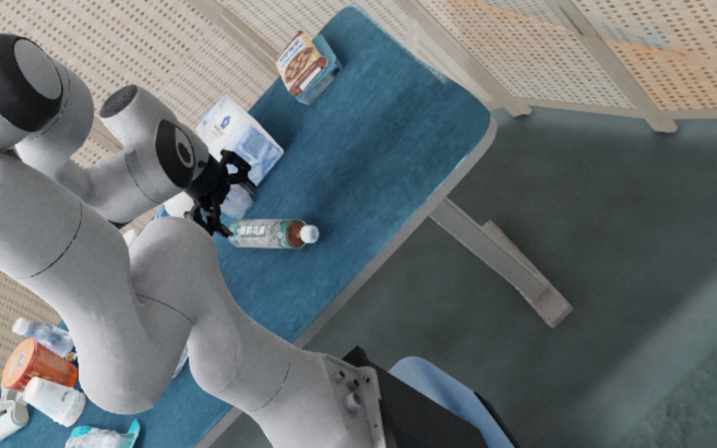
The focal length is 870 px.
### between the paper cup seen at (64, 397) and the surface at (257, 399) which is further from camera
(a) the paper cup seen at (64, 397)
(b) the surface at (257, 399)
(a) the paper cup seen at (64, 397)

### Quick one: depth of the drink bottle seen at (276, 235)?
(a) 0.37 m
(b) 1.54 m
(c) 0.76 m
(d) 0.18 m
(b) 1.54 m

### checking depth order, the surface at (527, 273) or the surface at (240, 213) nearer the camera?
(a) the surface at (527, 273)
(b) the surface at (240, 213)
(b) the surface at (240, 213)

### The surface at (195, 447) — depth?
(a) 2.18 m
(b) 1.48 m
(b) 1.48 m

### For this image, is the camera closer to the surface at (608, 113) or not, when compared with the surface at (10, 107)?
(a) No
(b) Yes
(a) No

### Report the depth value at the surface at (34, 10).
(a) 4.40 m
(b) 2.29 m
(b) 2.29 m

### Estimate how far the paper cup seen at (64, 397) lies from the drink bottle seen at (276, 235) in the physical scene.
(a) 1.31 m
(b) 2.83 m
(c) 0.61 m
(c) 0.61 m

